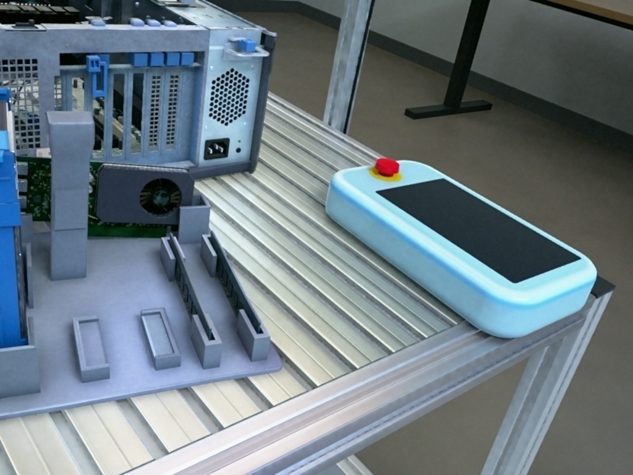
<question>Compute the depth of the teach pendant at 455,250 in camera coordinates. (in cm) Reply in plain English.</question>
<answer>That's 59.1 centimetres.</answer>
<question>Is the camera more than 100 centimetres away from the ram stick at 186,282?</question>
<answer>nope</answer>
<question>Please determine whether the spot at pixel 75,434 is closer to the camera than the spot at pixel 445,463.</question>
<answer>yep</answer>
